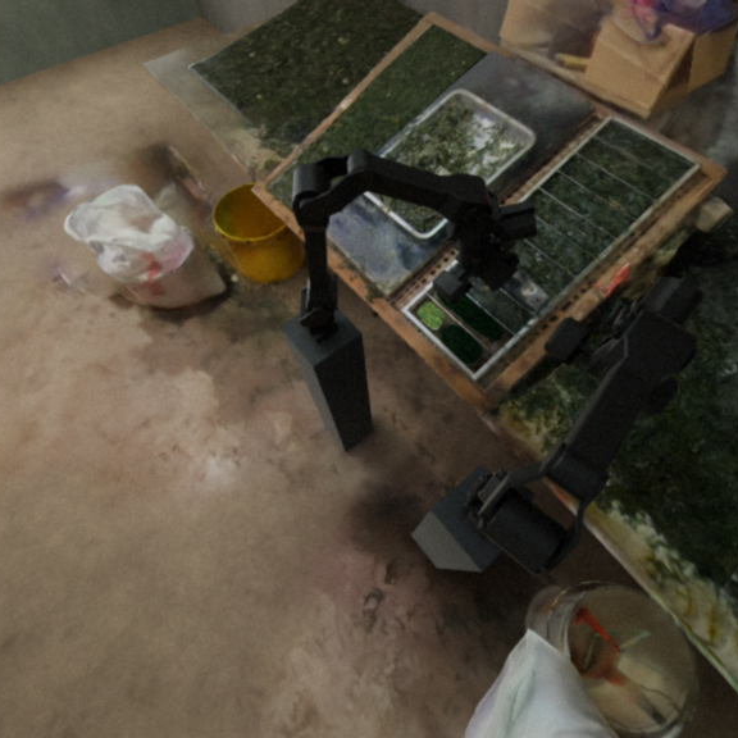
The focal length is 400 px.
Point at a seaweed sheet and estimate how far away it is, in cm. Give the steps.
Position in the image: (628, 176)
Edge pixels: (582, 147), (663, 193)
Span in pixels = sqrt((663 - 582)^2 + (193 - 147)^2) = 93 px
True span ≈ 21.9 cm
Distance from the camera = focal length * true span / span in pixels = 400 * 21.9 / 93 = 94.2 cm
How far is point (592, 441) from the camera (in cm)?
37.1
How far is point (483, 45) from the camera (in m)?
1.140
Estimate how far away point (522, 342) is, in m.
0.889
